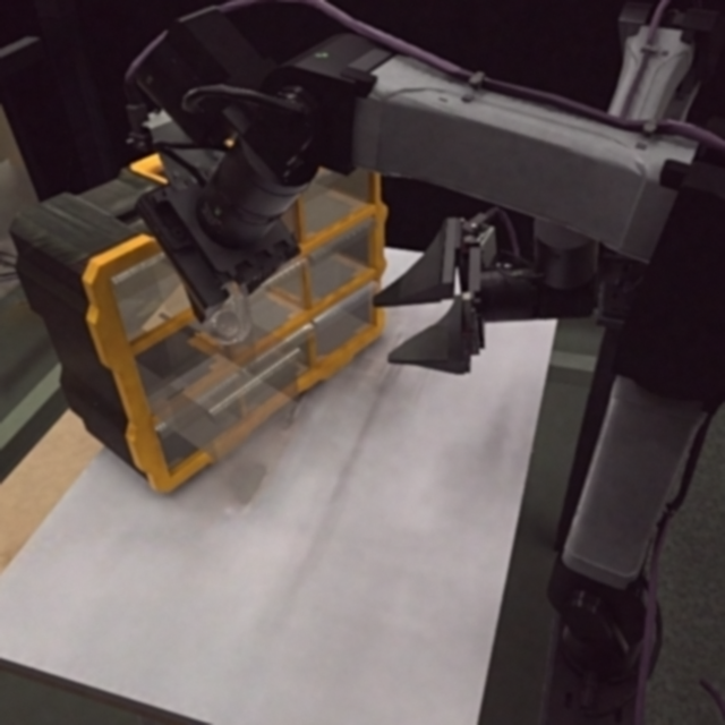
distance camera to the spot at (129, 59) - 190 centimetres
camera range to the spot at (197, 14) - 46 centimetres
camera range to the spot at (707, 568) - 148 centimetres
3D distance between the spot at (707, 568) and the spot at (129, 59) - 183 centimetres
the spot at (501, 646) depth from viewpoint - 136 centimetres
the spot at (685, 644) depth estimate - 136 centimetres
